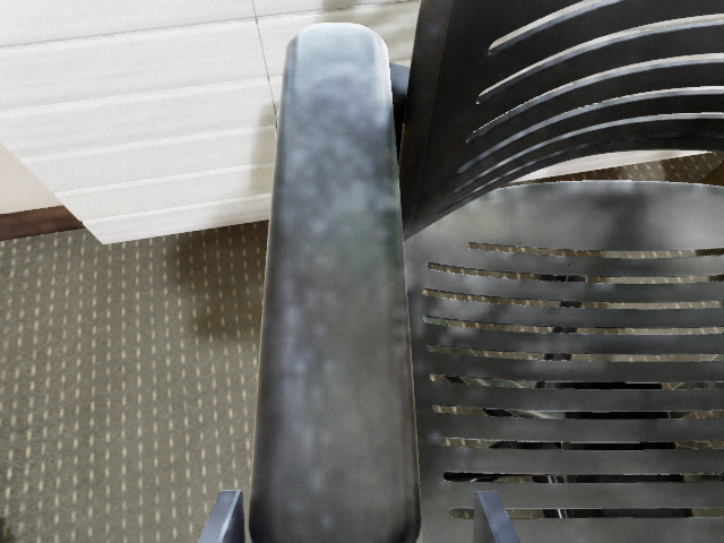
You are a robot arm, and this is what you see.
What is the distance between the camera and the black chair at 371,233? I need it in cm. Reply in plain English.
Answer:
About 19.2 cm from the camera.
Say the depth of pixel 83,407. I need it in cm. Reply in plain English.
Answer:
Estimated at 85.1 cm.
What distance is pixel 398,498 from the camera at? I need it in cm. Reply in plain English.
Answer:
It's roughly 15.7 cm from the lens.
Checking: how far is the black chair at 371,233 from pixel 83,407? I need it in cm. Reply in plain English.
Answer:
My estimate is 84.7 cm.
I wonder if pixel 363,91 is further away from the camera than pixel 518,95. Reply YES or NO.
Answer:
NO
